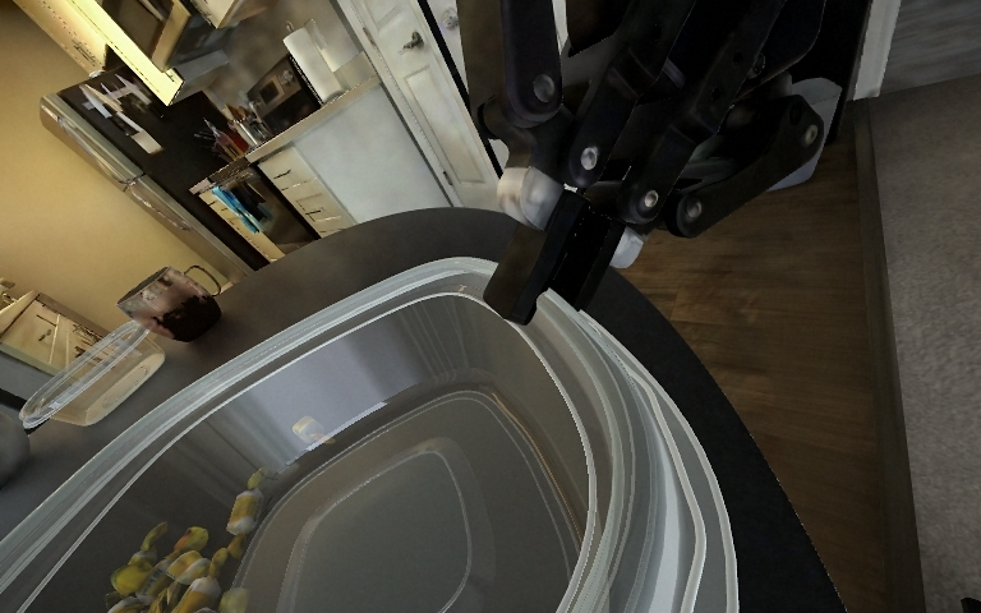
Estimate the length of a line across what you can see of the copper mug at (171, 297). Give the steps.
Real size ≈ 12.8 cm
Edges: (149, 276), (205, 331)
Size in the image = √((205 − 149)² + (331 − 276)²) = 78 px
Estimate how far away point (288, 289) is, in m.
0.53
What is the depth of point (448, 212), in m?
0.46
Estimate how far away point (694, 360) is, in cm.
17.7
